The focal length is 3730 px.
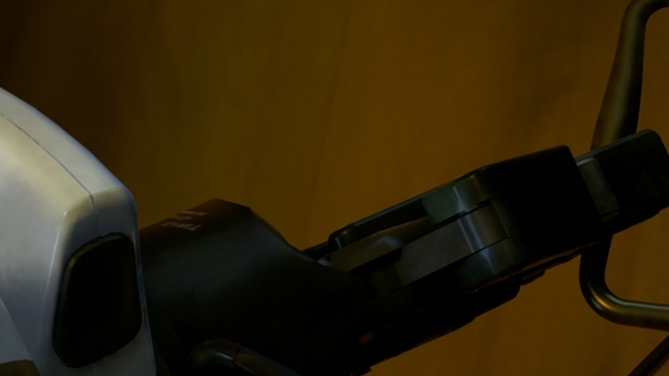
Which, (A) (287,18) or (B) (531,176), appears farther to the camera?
(A) (287,18)

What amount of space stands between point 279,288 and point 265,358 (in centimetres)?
4.1

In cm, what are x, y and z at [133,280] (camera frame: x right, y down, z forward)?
(-4.7, 2.1, 86.4)

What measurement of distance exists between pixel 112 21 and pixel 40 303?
2.984ft

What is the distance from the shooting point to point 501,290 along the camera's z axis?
3.148 ft

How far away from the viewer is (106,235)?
85.5 centimetres

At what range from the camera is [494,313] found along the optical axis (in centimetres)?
167.9

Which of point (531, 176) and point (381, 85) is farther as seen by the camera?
point (381, 85)

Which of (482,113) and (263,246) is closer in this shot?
(263,246)

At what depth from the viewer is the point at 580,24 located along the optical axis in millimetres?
1731

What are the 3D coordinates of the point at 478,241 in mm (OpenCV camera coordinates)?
(35, 13, 913)

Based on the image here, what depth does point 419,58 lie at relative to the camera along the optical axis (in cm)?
173.3

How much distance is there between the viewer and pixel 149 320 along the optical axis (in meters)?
0.90

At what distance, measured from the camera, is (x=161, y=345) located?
2.932ft

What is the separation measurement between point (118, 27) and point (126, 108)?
0.140 feet

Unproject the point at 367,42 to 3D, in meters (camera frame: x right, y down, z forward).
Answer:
(0.016, -0.068, 1.739)

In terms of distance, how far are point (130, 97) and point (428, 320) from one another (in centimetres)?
80.4

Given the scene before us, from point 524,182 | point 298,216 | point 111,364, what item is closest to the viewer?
point 111,364

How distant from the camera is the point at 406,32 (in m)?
1.74

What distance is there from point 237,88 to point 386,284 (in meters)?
0.82

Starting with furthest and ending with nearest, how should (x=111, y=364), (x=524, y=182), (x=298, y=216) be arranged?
(x=298, y=216) > (x=524, y=182) > (x=111, y=364)

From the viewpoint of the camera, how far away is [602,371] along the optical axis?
5.455 feet

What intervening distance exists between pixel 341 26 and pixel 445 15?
0.05 metres
